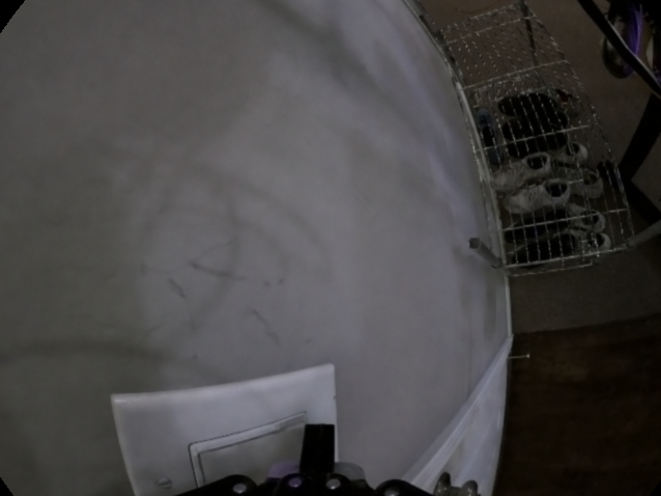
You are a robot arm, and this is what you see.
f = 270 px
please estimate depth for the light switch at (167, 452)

Approximately 72 mm

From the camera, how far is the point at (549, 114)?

Approximately 804 mm

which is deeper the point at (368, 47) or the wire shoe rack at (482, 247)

The wire shoe rack at (482, 247)

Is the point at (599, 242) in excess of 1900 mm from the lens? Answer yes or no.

No

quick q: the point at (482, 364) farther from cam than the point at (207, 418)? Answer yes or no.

Yes

